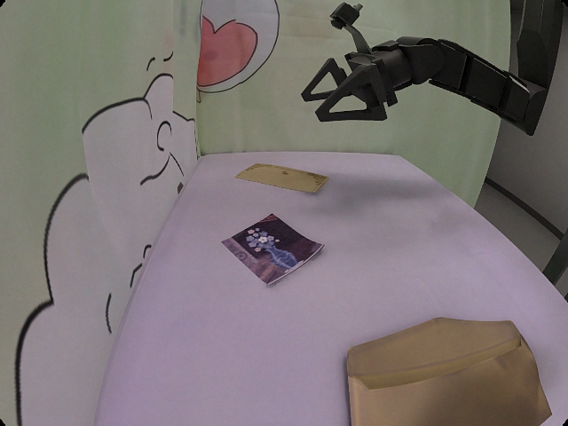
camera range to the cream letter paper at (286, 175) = 50 cm
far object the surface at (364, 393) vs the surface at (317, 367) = the surface at (317, 367)
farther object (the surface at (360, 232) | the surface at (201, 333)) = the surface at (360, 232)
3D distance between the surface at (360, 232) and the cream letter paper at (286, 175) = 22 cm
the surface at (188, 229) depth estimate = 33 cm
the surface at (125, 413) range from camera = 11 cm
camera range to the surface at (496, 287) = 22 cm
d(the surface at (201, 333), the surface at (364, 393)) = 15 cm
